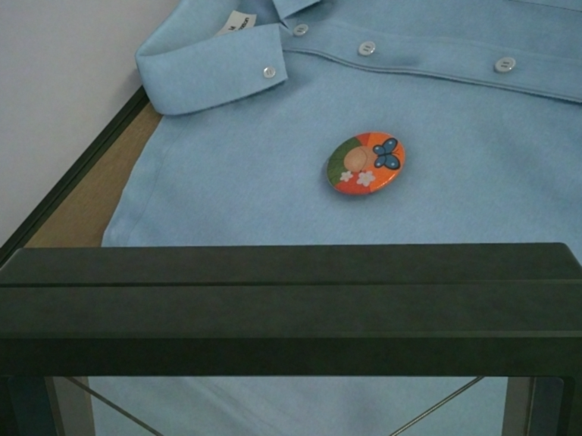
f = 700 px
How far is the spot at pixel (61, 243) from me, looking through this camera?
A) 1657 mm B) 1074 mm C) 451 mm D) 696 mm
C
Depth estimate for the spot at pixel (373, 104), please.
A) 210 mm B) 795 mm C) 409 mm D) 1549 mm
C
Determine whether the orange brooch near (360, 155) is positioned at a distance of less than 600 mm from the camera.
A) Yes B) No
A
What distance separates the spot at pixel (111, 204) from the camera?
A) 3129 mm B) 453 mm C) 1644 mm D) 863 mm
B
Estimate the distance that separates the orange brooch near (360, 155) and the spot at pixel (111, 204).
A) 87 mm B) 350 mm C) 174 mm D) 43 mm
C
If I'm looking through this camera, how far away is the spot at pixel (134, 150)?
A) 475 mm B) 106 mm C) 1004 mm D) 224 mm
A
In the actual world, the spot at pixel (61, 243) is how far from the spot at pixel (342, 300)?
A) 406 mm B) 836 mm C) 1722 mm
A
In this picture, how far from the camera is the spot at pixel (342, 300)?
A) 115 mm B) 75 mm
B
